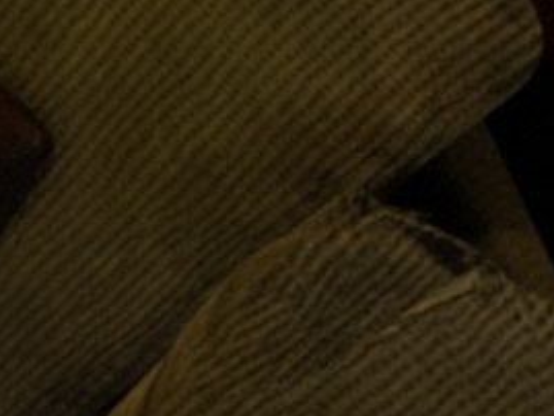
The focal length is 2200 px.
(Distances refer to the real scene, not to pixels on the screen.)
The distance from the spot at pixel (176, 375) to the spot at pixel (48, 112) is 0.140 metres.
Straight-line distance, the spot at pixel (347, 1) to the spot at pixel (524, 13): 0.079 metres.
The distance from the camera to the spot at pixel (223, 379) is 0.859 metres.
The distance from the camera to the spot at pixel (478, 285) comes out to 0.875 metres.
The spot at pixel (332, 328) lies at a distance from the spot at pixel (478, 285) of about 0.064 metres.
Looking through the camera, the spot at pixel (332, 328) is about 0.853 metres away.
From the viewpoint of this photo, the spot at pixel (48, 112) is 0.947 metres away.
